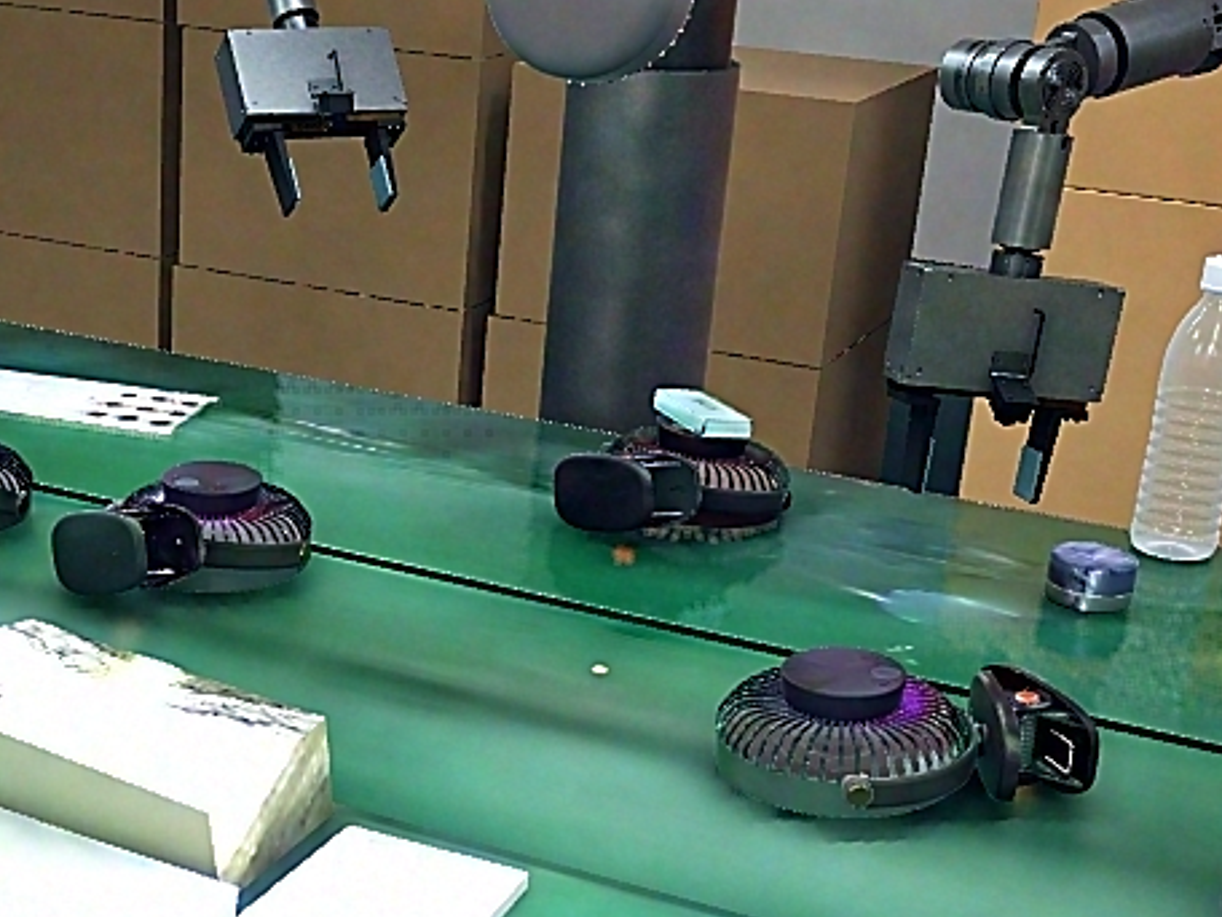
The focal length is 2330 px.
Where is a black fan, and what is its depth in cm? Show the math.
Pixel: (810, 744)
Edge pixels: (715, 731), (1098, 731)
Apparent size = 1098 - 715 = 383 px
Physical size ≈ 22.4 cm
Distance from the camera = focal length × physical size / apparent size = 2330 × 22.4 / 383 = 136.3 cm
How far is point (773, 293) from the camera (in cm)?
356.8
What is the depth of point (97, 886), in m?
1.205
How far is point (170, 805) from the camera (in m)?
1.210
